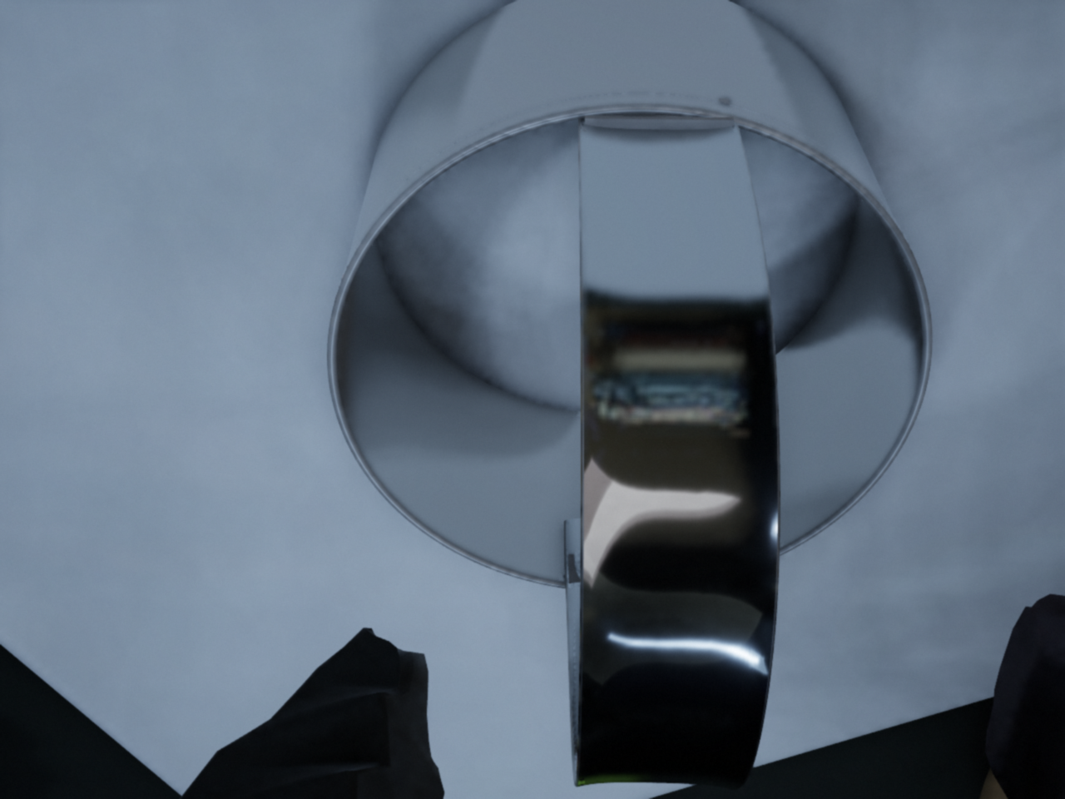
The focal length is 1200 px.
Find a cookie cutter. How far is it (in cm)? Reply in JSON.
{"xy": [720, 454], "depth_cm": 8.8}
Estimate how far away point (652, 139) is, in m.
0.11
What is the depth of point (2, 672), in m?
0.23
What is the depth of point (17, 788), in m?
0.25
